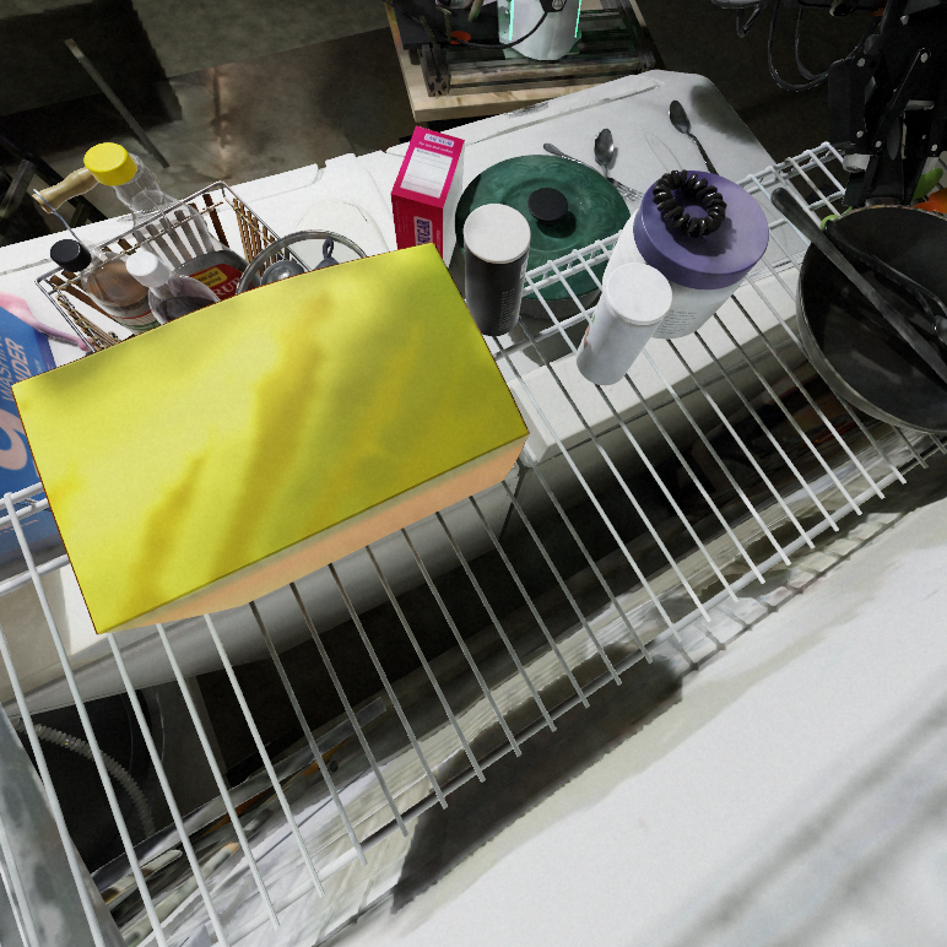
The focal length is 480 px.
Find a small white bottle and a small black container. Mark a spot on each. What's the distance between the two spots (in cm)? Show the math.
Small white bottle: pixel (615, 346), depth ~ 31.6 cm
Small black container: pixel (497, 293), depth ~ 31.5 cm
Difference across the image ~ 8.4 cm
Depth difference = 31.6 - 31.5 = 0.1 cm
Straight-line distance = sqrt(difference across the image**2 + depth difference**2) = sqrt(8.4**2 + 0.1**2) = 8.4 cm
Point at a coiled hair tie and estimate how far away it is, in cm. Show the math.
Pixel: (712, 206)
Opposite edges: (663, 175), (717, 229)
Apparent size = sqrt((717 - 663)**2 + (229 - 175)**2) = 76 px
Actual size ~ 5.0 cm
Distance from the camera = focal length * actual size / apparent size = 480 * 5.0 / 76 = 31.6 cm
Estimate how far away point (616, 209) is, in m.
0.660
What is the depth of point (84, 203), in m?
1.394
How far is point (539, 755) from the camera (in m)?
0.362
